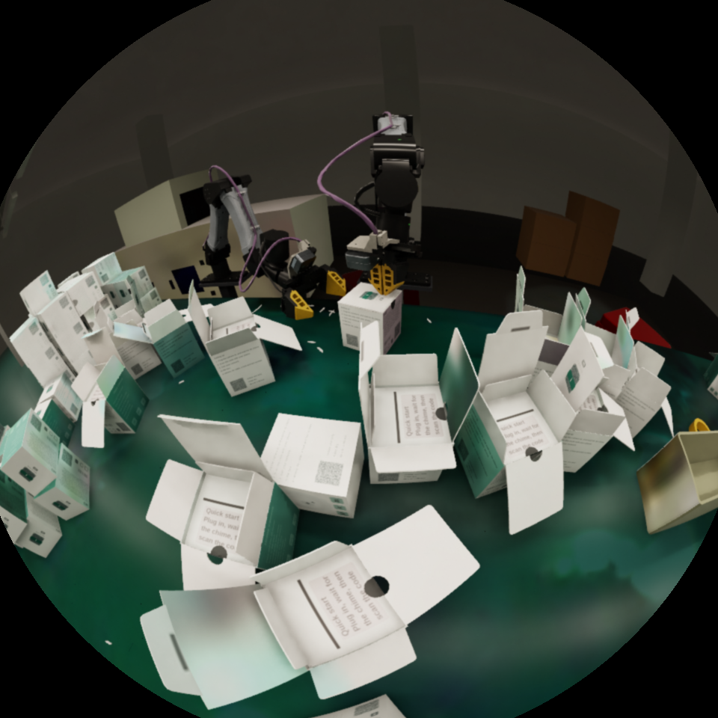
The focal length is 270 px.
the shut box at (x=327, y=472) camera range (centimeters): 24.8
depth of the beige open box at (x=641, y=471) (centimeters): 23.3
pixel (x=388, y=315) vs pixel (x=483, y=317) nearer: pixel (x=388, y=315)
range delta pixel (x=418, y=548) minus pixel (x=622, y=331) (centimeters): -8.1
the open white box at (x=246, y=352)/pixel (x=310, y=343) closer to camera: open white box at (x=246, y=352)
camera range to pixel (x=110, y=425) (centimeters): 35.9
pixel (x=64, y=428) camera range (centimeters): 33.9
